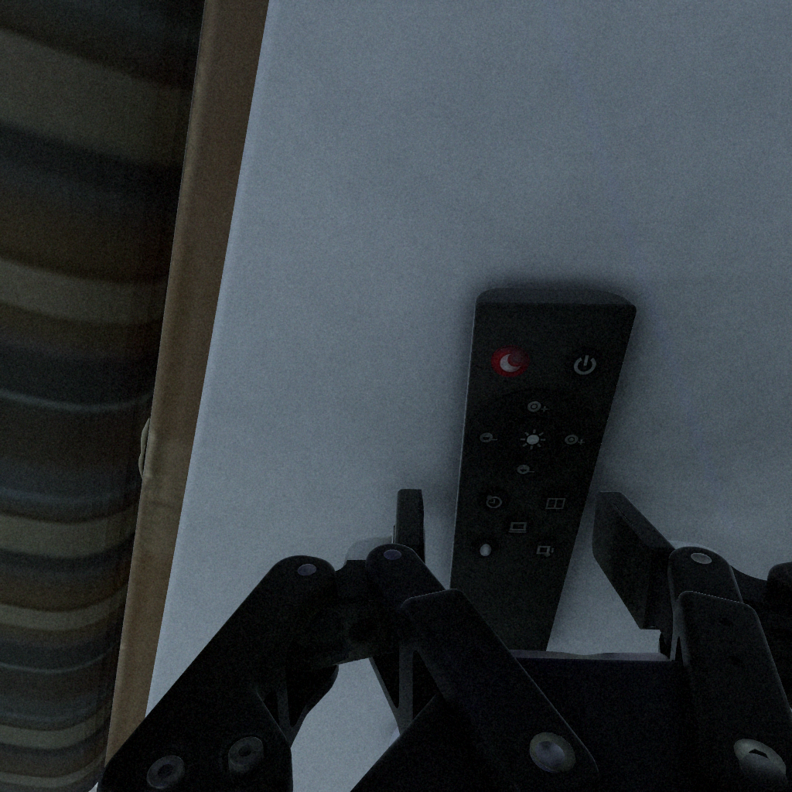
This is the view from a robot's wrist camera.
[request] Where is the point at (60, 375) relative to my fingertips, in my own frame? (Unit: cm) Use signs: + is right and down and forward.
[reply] (-17, -3, 5)
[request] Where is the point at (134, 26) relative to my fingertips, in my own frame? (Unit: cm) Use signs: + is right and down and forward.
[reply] (-11, -14, 2)
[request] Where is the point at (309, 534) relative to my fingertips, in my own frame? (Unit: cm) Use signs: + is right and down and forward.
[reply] (-7, 2, 2)
